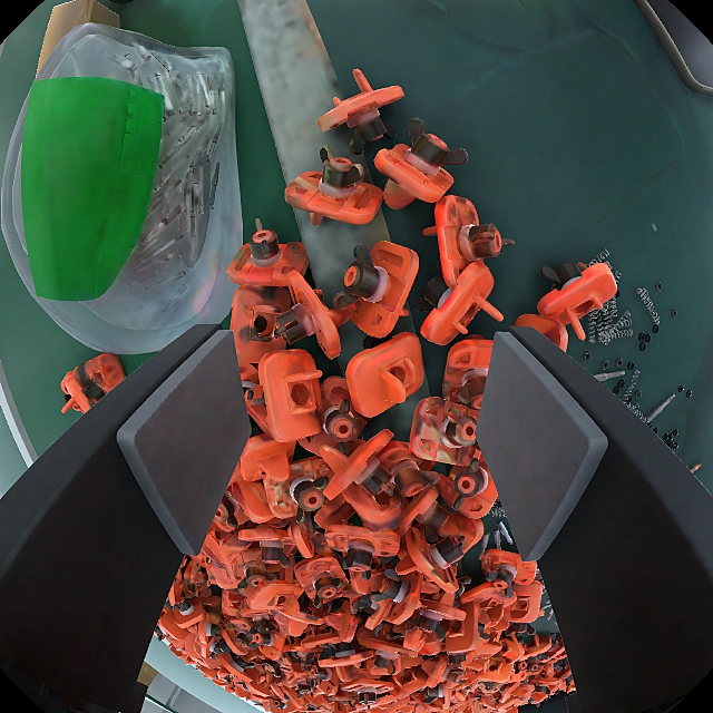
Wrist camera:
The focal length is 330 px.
(1) Please report the distance between the lens and the orange plastic fitting at 360,113. Answer in millimetres.
Solution: 102 millimetres.
(2) Depth estimate for the spot at pixel 594,95, please. Answer in millimetres.
Solution: 94 millimetres.
(3) Is it the case that the spot at pixel 28,384 is closer to the camera than the spot at pixel 477,391? (yes/no)
Solution: No.
(4) Depth-wise, which is further back, the spot at pixel 588,287 or the spot at pixel 269,323?
Solution: The spot at pixel 269,323.
(5) Is the spot at pixel 519,30 nearer than 40 millimetres to the camera or not? (yes/no)
Solution: No.
(6) Estimate the distance from the camera to the spot at pixel 325,586. Answer in millimetres.
Solution: 153 millimetres.
(7) How far is the spot at pixel 588,287 located from the orange plastic fitting at 360,113 (millimetres)?
Solution: 110 millimetres.
